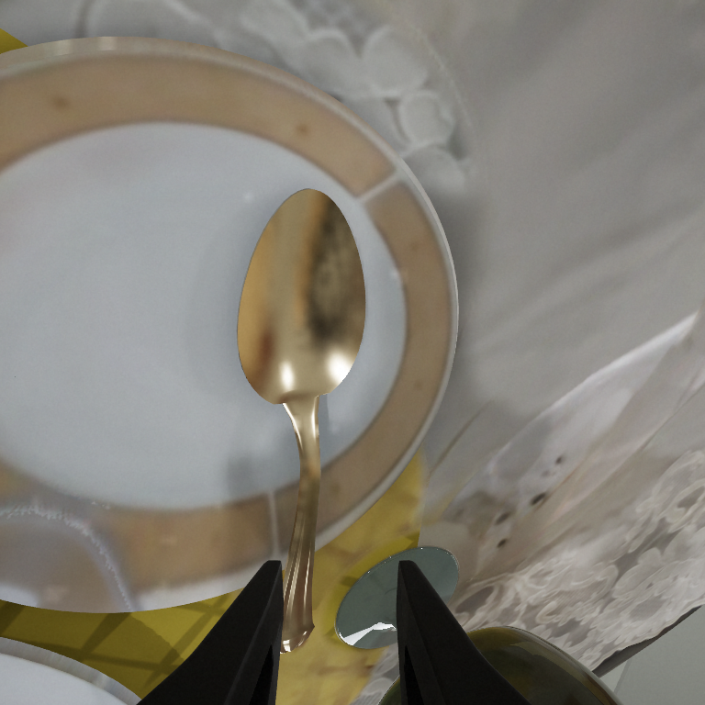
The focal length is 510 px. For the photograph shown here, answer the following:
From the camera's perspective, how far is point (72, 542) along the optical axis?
0.435 feet

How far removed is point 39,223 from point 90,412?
47 mm

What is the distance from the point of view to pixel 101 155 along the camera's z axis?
97 millimetres

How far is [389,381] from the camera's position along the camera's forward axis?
150 mm

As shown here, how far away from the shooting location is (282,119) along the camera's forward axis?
102 millimetres

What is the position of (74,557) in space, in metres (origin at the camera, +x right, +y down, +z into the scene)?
(-0.072, 0.054, 0.133)

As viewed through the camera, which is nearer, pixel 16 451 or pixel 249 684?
pixel 249 684

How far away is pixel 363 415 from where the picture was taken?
0.154 m

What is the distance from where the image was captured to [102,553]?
137 mm

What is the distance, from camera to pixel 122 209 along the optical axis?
10.7 cm

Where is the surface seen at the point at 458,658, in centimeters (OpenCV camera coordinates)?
(1.4, 4.1, 6.8)

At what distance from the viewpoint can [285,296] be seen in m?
0.128

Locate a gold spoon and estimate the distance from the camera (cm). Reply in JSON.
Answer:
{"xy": [296, 316], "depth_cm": 13.3}

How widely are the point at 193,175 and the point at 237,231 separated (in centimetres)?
1.6

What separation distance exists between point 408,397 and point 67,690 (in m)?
0.127

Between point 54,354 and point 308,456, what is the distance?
65 millimetres

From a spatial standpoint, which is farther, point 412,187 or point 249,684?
point 412,187
